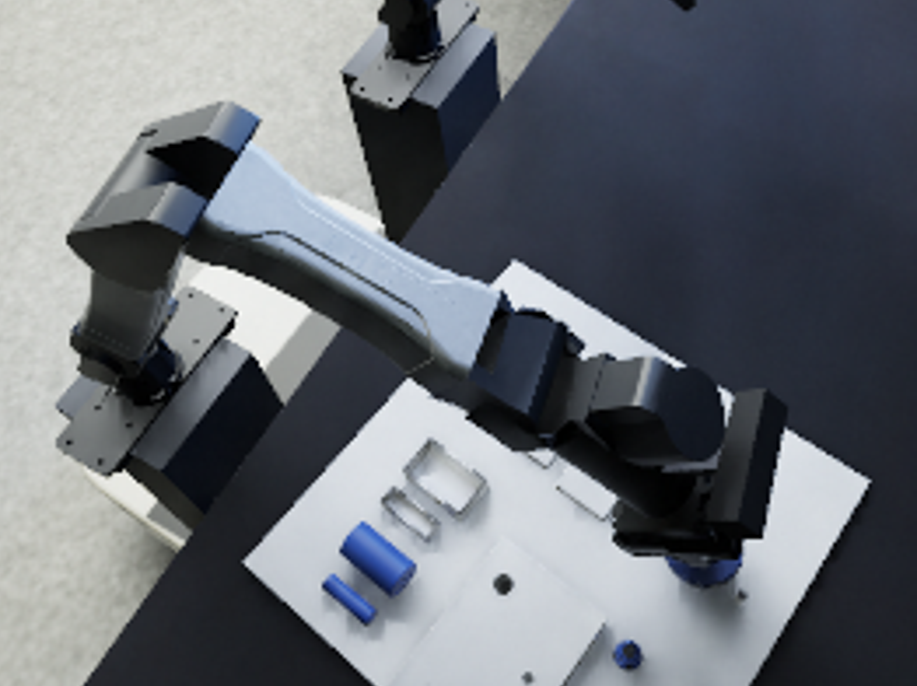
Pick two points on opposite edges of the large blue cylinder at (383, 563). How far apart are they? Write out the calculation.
True size: about 6.1 cm
Endpoints: (350, 535), (407, 583)
Size in pixels = sqrt((407 - 350)^2 + (583 - 535)^2) = 75 px
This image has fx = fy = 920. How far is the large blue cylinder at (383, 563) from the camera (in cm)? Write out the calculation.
Distance from the camera = focal length * true size / size in pixels = 920 * 6.1 / 75 = 74.8 cm
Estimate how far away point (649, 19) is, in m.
1.132
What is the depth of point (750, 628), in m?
0.731
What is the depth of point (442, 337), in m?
0.549
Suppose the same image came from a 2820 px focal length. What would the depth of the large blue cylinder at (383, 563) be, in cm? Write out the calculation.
Distance from the camera = focal length * true size / size in pixels = 2820 * 6.1 / 75 = 229.4 cm
